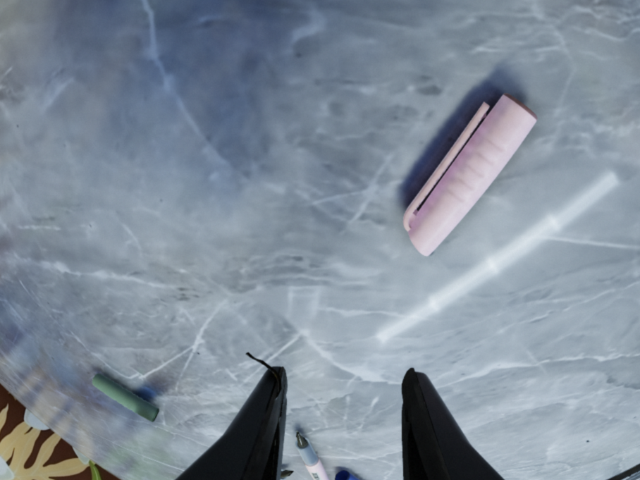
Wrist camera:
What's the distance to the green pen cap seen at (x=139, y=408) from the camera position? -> 24.2 cm.
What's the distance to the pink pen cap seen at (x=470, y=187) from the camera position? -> 10.2 cm.
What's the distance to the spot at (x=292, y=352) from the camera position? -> 17.7 cm.
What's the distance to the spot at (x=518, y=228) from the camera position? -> 12.0 cm.
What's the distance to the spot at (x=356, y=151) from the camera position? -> 11.8 cm.
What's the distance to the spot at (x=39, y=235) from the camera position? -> 17.9 cm.
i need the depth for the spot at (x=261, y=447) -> 6.4 cm.
